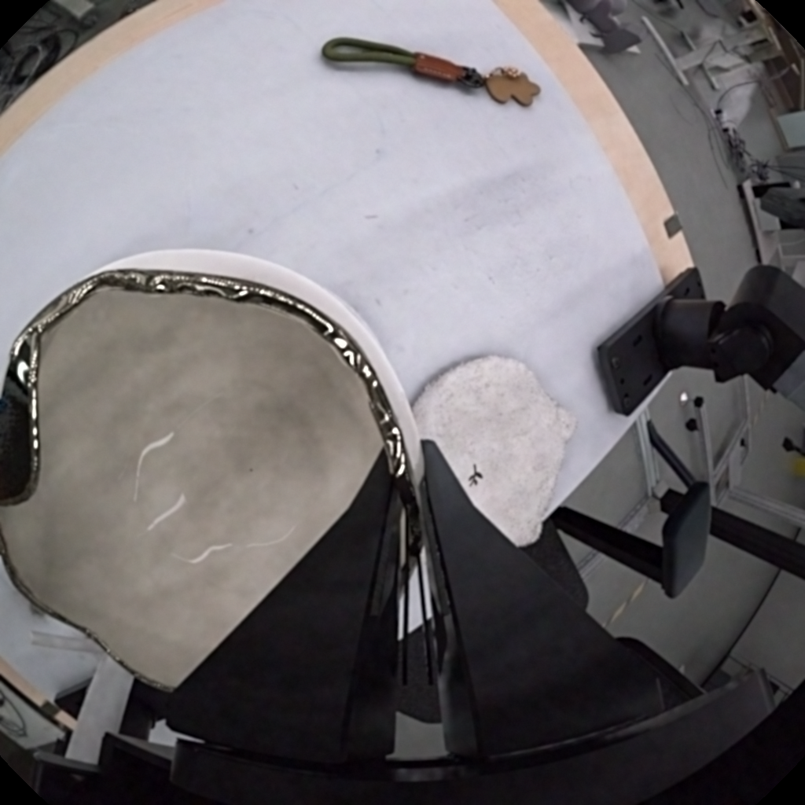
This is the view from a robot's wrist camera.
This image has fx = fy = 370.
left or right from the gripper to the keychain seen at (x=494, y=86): Right.
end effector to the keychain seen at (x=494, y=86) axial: 24 cm.
